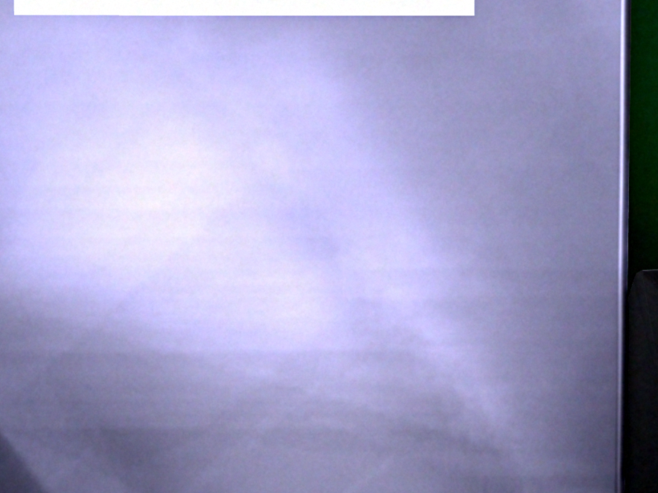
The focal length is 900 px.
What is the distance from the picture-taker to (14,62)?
0.281 ft

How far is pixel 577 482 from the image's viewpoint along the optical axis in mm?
89

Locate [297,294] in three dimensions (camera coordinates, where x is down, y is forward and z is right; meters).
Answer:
(0.005, 0.087, -0.003)

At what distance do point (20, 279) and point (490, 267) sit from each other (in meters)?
0.045

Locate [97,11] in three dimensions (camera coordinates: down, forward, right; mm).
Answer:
(-22, 85, -22)

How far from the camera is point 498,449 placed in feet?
0.290

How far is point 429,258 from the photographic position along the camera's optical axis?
87 mm

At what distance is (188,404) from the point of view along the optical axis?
8.8 centimetres

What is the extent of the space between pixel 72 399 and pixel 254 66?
3.7cm

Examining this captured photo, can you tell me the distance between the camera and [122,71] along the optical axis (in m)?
0.086

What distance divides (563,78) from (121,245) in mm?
46

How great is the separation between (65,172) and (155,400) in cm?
2.4

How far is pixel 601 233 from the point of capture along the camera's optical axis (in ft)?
0.286

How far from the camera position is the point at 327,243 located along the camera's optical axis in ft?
0.285

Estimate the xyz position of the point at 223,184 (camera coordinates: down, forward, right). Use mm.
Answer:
(-6, 86, -10)

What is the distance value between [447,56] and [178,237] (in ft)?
0.103

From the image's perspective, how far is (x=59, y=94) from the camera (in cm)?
8.6

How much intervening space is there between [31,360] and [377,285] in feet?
0.112
